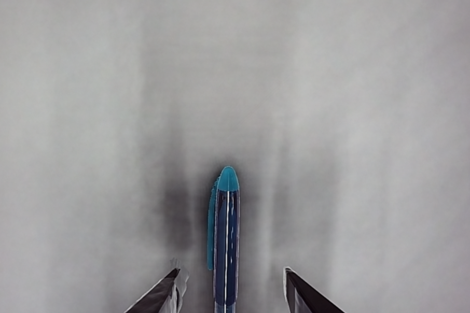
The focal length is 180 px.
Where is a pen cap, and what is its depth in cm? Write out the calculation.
Location: (225, 209)
Edges: (221, 305), (224, 167)
Size in the image = sqrt((224 - 221)^2 + (305 - 167)^2) = 138 px
Real size: about 6.6 cm
Depth = focal length * real size / size in the image = 180 * 6.6 / 138 = 8.6 cm
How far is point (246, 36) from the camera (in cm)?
9.2
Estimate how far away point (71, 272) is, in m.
0.098
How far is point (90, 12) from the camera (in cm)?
9.0
